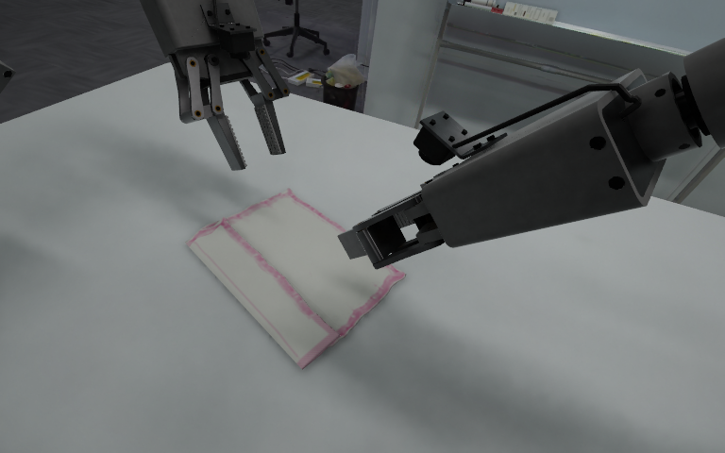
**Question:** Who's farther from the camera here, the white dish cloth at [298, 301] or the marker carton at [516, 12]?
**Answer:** The marker carton.

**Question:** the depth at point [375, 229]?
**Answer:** About 24.1 cm.

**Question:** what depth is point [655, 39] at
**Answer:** About 125.0 cm.

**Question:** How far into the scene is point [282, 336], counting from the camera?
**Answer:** About 35.9 cm.

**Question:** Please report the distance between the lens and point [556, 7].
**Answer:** About 131.1 cm.

